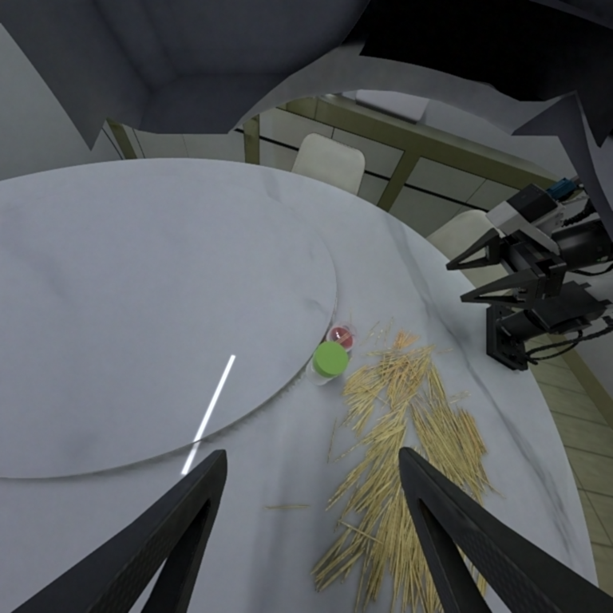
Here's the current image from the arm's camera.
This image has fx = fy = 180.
**Question:** up or down in the picture so the gripper points at point [274, 470]
Answer in a sentence.
**Answer:** In the wrist camera image, pointing straight at point [274, 470] requires the gripper to move down.

**Question:** To grab point [17, 414], do I steer left or right? Answer in a sentence.
**Answer:** Measured against the claw, point [17, 414] lies left.

**Question:** How much farther forward along the gripper's pointing direction is point [274, 470] than the fingertips? Answer in a sentence.
**Answer:** Along the tool axis, point [274, 470] sits beyond the tool tip by 132 millimetres.

